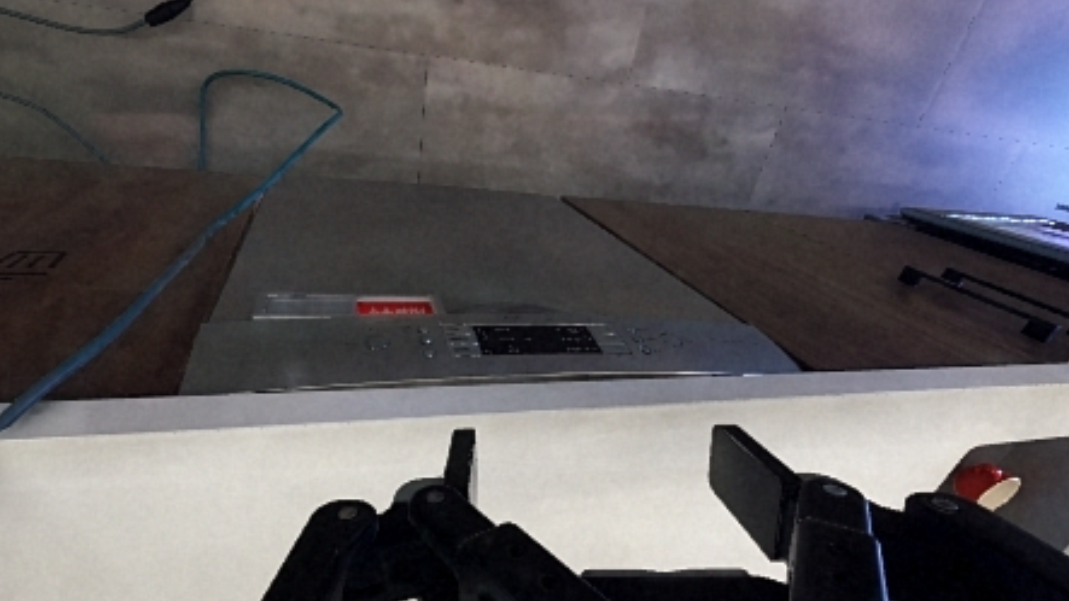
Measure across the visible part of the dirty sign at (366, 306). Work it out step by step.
Real size ~ 17.6 cm
Endpoints: (253, 306), (444, 306)
Size in pixels = 444 - 253 = 191 px
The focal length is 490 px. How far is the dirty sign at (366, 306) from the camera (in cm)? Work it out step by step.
Distance from the camera = focal length * real size / size in pixels = 490 * 17.6 / 191 = 45.2 cm
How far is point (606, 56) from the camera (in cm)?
107.8
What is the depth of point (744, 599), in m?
0.082
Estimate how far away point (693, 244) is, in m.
0.903
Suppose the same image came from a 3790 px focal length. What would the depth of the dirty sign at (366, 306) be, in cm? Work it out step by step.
Distance from the camera = focal length * real size / size in pixels = 3790 * 17.6 / 191 = 349.2 cm
